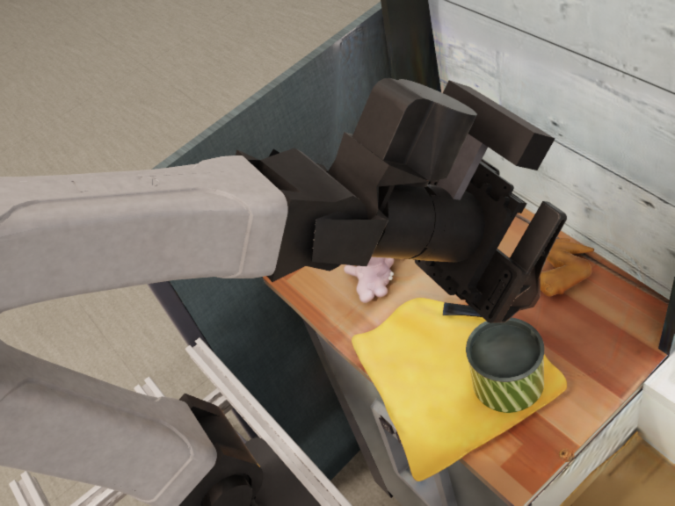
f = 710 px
Prompt: Tell me how far into the scene the open tin can @ (509, 367) sits, measured from the camera.
Response: around 62 centimeters

Prompt: Which of the yellow cloth @ (405, 371) and the spot at (92, 294) is at the greater distance from the camera?
Response: the spot at (92, 294)

Prompt: Estimate the camera's range to the spot at (273, 150).
Response: around 46 centimeters

Prompt: How far back from the lens is the spot at (349, 475)?
Response: around 122 centimeters

Prompt: In this picture, how far from the camera is the spot at (90, 249)?
Response: around 36 centimeters

Prompt: depth of the spot at (146, 306)
Response: around 160 centimeters

